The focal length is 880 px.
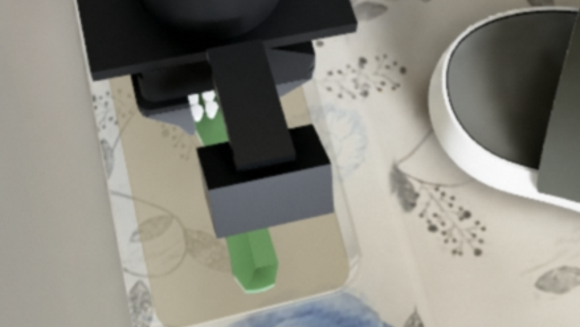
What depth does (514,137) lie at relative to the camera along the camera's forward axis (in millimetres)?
456

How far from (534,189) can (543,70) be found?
0.212 feet

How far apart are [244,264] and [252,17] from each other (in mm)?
133

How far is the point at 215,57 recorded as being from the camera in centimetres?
31.2

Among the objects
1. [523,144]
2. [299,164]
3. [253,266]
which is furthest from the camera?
[523,144]

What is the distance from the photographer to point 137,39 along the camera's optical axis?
332mm

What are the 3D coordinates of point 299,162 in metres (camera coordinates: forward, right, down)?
(0.298, 0.003, 0.000)

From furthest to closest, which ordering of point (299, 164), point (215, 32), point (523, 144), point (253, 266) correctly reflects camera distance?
point (523, 144) → point (253, 266) → point (215, 32) → point (299, 164)

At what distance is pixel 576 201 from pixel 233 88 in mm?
224

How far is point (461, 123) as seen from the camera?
44.8cm

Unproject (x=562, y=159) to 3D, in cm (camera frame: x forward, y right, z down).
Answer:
(42.5, 13.1, -0.2)

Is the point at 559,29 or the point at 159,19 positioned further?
the point at 559,29

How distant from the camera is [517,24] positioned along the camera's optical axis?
0.469 meters

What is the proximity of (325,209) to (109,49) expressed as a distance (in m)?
0.101

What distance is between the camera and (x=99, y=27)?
0.334 meters

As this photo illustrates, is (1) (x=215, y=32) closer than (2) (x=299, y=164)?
No

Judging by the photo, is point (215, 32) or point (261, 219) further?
point (215, 32)

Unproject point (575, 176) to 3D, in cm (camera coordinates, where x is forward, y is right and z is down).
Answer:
(42.9, 13.9, 0.6)

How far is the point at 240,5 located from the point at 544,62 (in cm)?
21.4

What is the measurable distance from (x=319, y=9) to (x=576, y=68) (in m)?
0.147

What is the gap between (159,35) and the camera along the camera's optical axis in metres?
0.333

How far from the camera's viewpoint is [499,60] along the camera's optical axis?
0.466 meters

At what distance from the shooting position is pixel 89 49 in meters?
0.329
